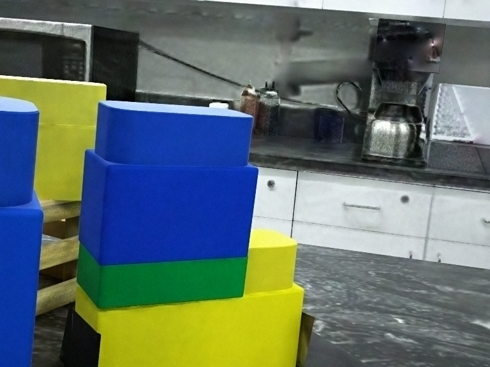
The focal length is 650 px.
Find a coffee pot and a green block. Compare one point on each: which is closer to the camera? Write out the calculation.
Coffee pot: pixel (389, 126), depth: about 200.9 cm
Green block: pixel (222, 285), depth: about 26.8 cm
Compare the depths: 26.8 < 200.9
Closer: green block
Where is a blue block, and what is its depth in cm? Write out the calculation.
Position in the image: (207, 201)
Edges: (83, 181), (255, 193)
Span in pixels = sqrt((255 - 83)^2 + (193 - 181)^2) = 172 px
Real span: about 6.8 cm
Depth = focal length * real span / span in pixels = 650 * 6.8 / 172 = 25.7 cm
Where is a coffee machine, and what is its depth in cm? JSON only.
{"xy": [408, 77], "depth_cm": 199.5}
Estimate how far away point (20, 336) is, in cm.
14.1
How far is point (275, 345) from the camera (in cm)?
28.9
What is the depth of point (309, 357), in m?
0.310
